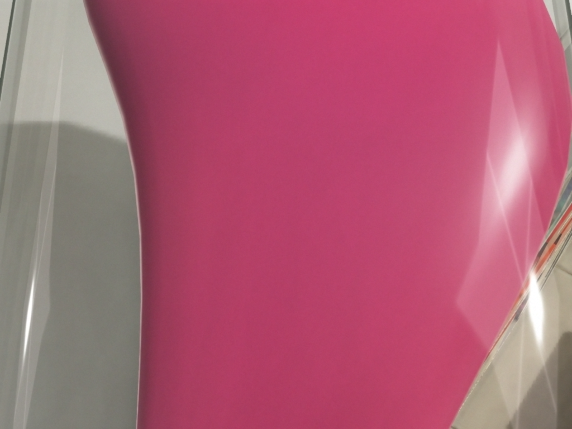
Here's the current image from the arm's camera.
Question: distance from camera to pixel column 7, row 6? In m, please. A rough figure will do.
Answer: approx. 0.24m

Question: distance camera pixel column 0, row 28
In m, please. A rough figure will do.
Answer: approx. 0.23m

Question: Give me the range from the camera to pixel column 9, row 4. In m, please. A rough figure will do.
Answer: approx. 0.24m

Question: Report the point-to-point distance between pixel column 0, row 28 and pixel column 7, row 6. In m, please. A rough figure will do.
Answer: approx. 0.01m

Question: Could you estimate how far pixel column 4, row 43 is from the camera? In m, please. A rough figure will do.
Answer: approx. 0.23m

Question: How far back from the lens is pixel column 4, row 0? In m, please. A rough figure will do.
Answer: approx. 0.24m

